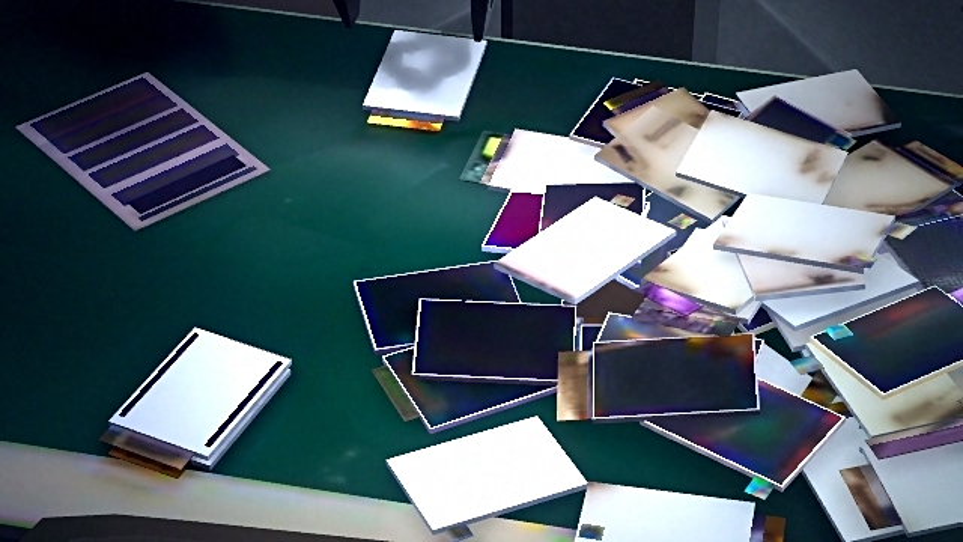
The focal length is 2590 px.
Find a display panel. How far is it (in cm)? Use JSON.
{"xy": [677, 277], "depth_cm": 103.3}
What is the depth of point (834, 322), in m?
1.023
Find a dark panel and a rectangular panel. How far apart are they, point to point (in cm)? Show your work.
Dark panel: pixel (686, 377), depth: about 99.3 cm
Rectangular panel: pixel (486, 344), depth: about 102.2 cm
Offset in the image plane: about 7.8 cm
Depth offset = 102.2 - 99.3 = 2.9 cm
Distance = sqrt(offset in the image plane^2 + depth offset^2) = sqrt(7.8^2 + 2.9^2) = 8.3 cm
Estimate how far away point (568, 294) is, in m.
1.031
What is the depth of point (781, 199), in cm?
107.3
